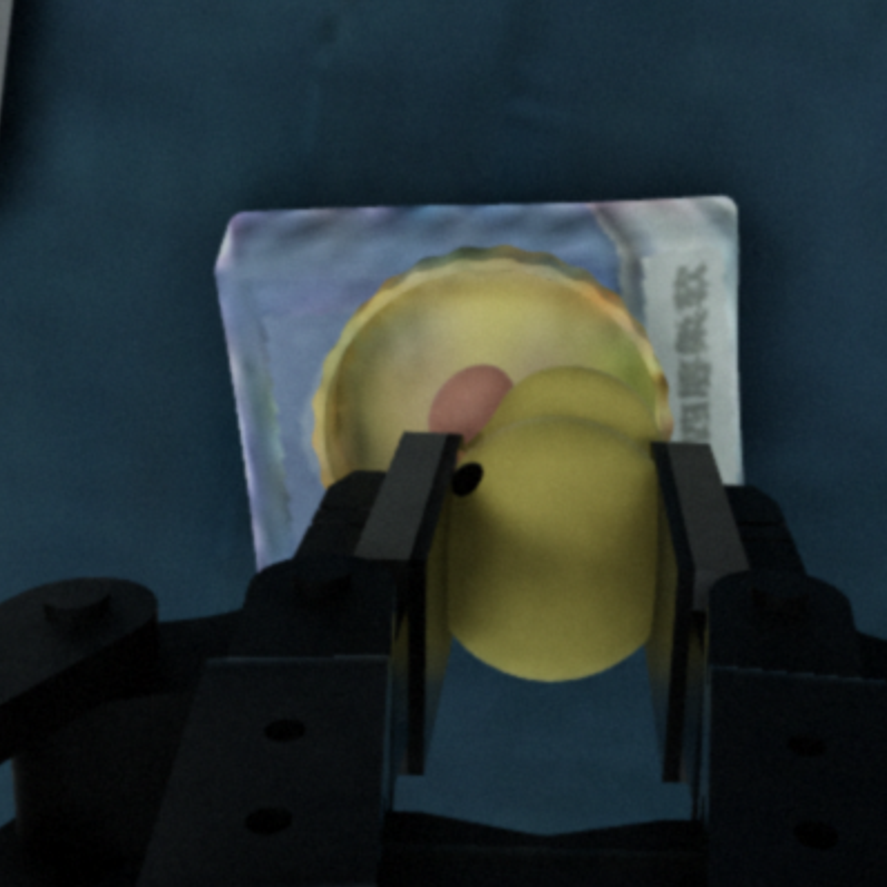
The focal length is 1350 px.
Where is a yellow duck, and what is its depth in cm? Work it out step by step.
Position in the image: (518, 493)
Edges: (539, 679), (546, 368)
Span in pixels = sqrt((546 - 539)^2 + (679 - 368)^2) = 311 px
Physical span: about 3.5 cm
Depth = focal length * physical span / span in pixels = 1350 * 3.5 / 311 = 15.2 cm
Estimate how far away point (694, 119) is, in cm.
20.1
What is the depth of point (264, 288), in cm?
18.2
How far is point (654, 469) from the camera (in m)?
0.146
